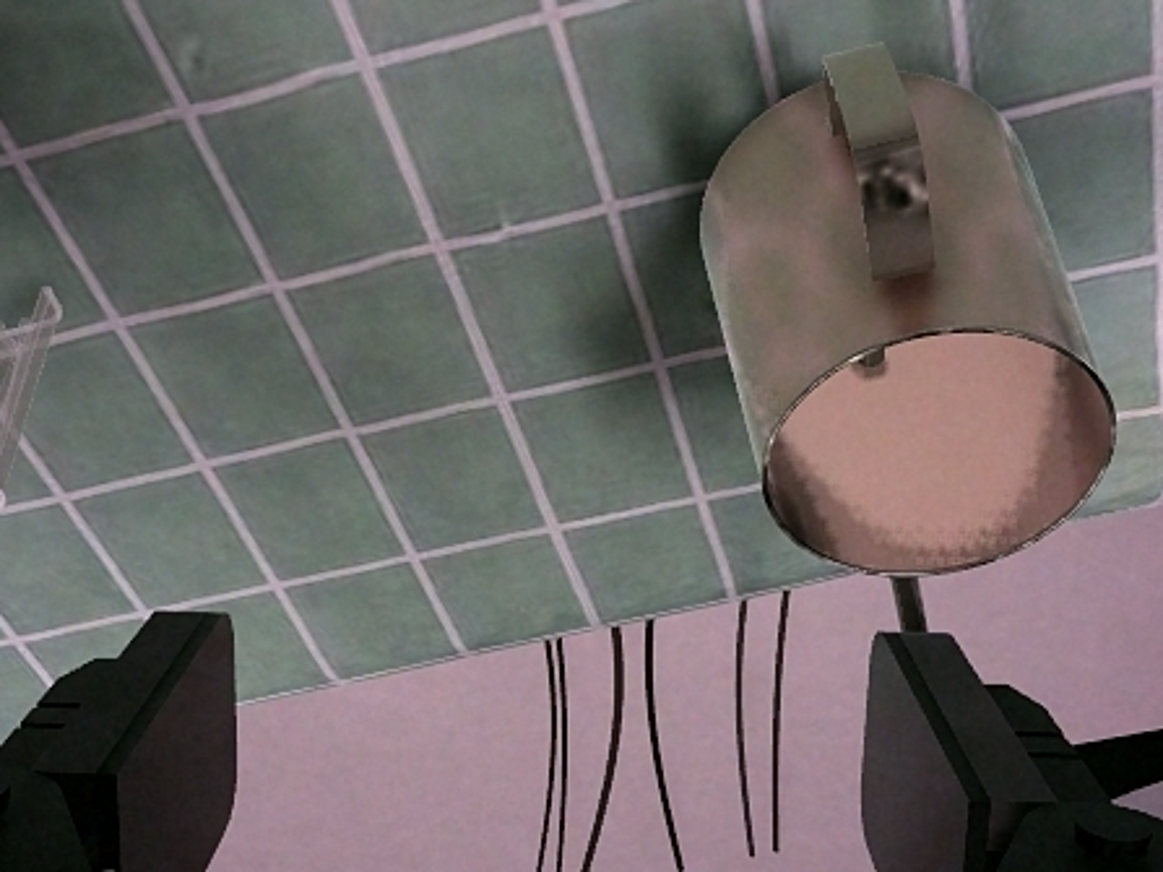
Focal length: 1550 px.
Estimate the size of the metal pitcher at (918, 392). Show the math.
Physical size ≈ 10.1 cm
Endpoints: (810, 86), (979, 566)
Size in pixels = √((979 - 810)² + (566 - 86)²) = 509 px
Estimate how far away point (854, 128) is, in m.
0.254
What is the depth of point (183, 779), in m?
0.135
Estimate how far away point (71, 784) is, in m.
0.115
